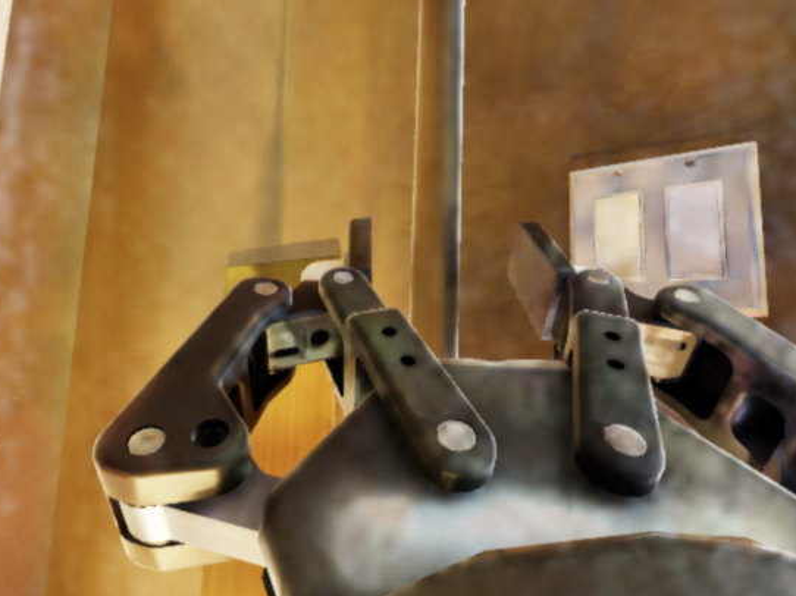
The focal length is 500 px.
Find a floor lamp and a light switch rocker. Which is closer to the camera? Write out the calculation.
Floor lamp: at (435, 2), depth ≈ 17.1 cm
Light switch rocker: at (626, 234), depth ≈ 36.2 cm
Depths: 17.1 < 36.2
Closer to the camera: floor lamp
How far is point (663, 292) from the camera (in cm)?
11.9
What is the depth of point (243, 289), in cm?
11.8
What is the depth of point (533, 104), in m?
0.43
